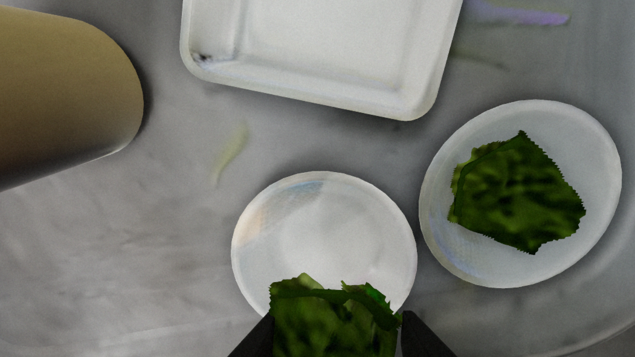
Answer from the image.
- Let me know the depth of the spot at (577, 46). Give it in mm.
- 115 millimetres or so.
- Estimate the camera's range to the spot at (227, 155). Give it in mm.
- Approximately 133 millimetres.
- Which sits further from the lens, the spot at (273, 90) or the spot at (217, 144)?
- The spot at (217, 144) is farther.
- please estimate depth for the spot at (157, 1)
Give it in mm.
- The camera is 117 millimetres from the spot at (157, 1).
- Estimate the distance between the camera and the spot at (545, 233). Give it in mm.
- 116 millimetres or so.
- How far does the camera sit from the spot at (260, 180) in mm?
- The spot at (260, 180) sits about 136 millimetres away.
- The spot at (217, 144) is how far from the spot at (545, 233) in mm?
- That's roughly 134 millimetres.
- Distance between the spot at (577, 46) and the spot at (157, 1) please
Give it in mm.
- 157 millimetres
